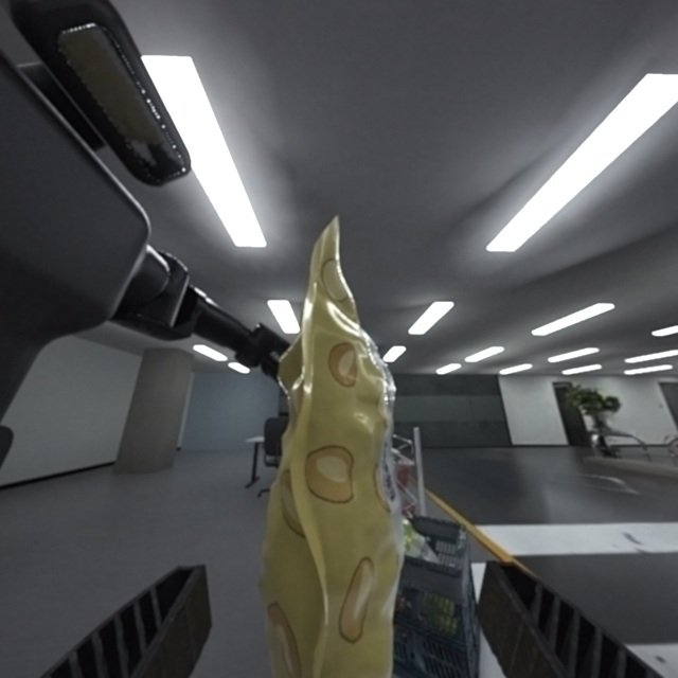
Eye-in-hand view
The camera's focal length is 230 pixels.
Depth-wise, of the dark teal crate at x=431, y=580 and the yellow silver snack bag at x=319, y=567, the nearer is the yellow silver snack bag.
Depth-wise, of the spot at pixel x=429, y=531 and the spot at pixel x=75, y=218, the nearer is the spot at pixel x=75, y=218.
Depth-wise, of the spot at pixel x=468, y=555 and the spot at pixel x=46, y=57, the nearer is the spot at pixel x=46, y=57.
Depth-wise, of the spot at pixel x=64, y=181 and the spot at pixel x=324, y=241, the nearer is the spot at pixel x=324, y=241.
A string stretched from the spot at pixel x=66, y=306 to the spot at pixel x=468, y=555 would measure 76.1cm.
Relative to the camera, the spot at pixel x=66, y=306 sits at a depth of 23.9cm.
